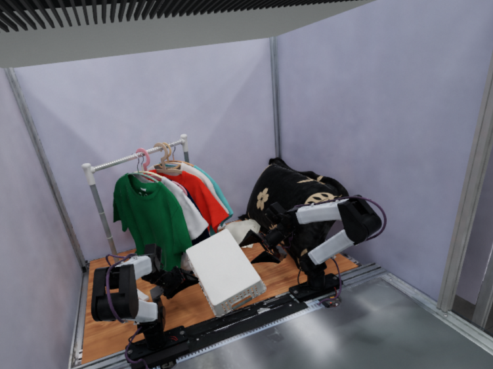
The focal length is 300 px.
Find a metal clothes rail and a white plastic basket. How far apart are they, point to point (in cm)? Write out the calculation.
Metal clothes rail: at (88, 171), depth ≈ 109.7 cm
White plastic basket: at (216, 263), depth ≈ 111.2 cm
Gap in the image plane ≈ 57.6 cm
Depth gap = 111.2 - 109.7 = 1.5 cm
Straight-line distance = √(gap in the image plane² + depth gap²) = √(57.6² + 1.5²) = 57.6 cm
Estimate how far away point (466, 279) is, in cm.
106.7
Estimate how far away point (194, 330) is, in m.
1.042
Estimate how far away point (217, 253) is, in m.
1.138
